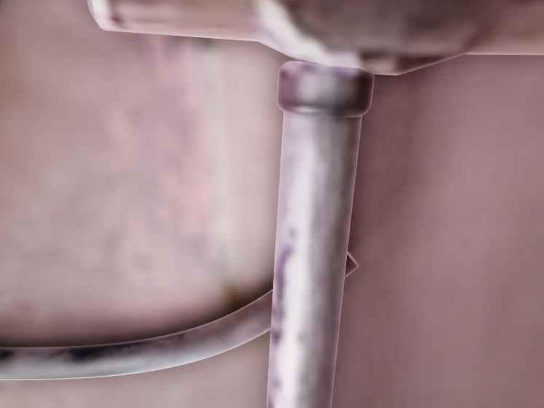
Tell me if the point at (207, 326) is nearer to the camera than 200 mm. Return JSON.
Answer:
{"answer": true}
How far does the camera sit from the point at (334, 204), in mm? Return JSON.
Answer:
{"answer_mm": 132}
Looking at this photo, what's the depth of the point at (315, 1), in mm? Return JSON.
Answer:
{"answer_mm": 112}
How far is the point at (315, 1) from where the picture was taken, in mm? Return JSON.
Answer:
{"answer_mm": 112}
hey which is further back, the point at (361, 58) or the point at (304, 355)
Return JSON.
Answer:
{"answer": "point at (304, 355)"}
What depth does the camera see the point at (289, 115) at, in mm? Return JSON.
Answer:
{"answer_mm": 130}
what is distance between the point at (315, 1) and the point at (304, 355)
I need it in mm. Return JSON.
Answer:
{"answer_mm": 87}
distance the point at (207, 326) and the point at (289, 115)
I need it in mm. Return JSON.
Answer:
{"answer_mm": 71}
